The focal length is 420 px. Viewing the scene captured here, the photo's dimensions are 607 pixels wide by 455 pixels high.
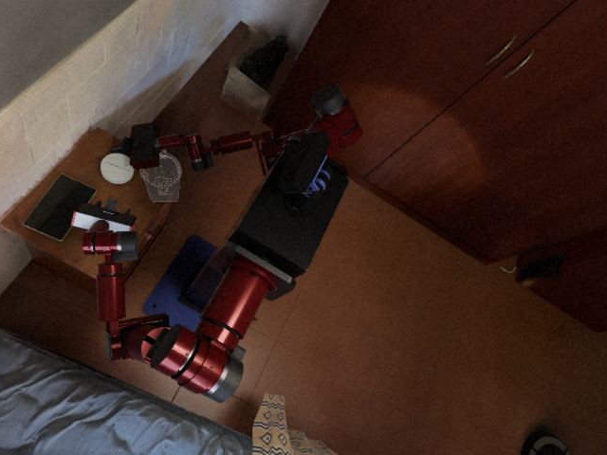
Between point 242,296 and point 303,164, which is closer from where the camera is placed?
point 303,164

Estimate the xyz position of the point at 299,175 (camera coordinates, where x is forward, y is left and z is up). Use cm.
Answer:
(80.3, 0.9, 10.0)

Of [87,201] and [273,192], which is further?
[87,201]

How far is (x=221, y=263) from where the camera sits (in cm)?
100.9

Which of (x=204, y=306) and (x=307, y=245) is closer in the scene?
(x=307, y=245)

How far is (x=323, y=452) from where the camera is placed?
1.528m

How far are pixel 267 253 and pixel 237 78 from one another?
5.329 ft

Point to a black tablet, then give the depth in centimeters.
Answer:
[54, 223], 132.1 centimeters

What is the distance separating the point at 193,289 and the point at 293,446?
2.285 feet

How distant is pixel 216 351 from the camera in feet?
2.862

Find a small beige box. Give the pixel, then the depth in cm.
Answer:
[241,87], 227.2 cm

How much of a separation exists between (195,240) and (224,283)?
110.9 centimetres

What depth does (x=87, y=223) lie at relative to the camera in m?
1.149

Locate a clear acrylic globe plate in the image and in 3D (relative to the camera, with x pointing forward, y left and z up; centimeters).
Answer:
[169, 172], at (153.0, 49.0, 20.2)

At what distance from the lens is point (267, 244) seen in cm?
92.0

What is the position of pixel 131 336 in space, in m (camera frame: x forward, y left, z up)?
(0.998, 0.409, -0.258)

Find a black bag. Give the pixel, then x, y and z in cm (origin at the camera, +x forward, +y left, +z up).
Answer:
[259, 61], at (232.2, 24.6, 92.7)

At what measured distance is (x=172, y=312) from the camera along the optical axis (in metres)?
1.846

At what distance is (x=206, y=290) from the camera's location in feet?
5.295

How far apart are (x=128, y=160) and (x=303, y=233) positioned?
81.7 centimetres

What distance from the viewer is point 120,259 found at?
1054 millimetres
